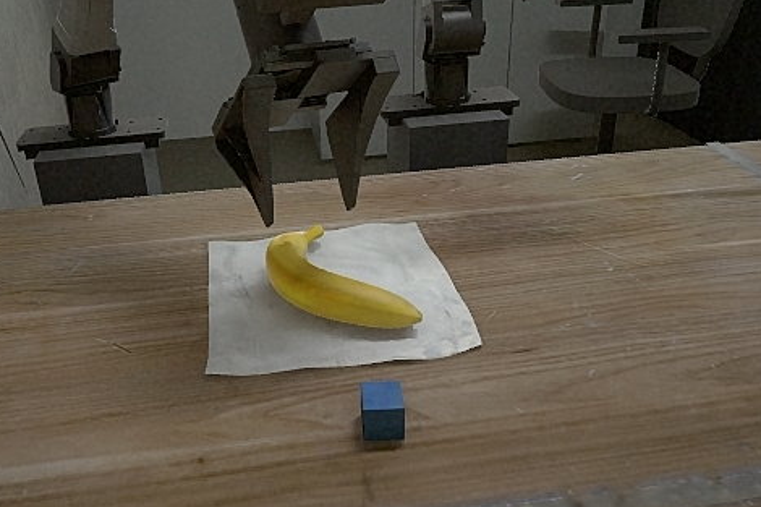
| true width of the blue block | 2.6 centimeters. |
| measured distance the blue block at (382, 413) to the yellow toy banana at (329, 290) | 12.7 centimeters. |
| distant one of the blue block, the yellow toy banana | The yellow toy banana. |
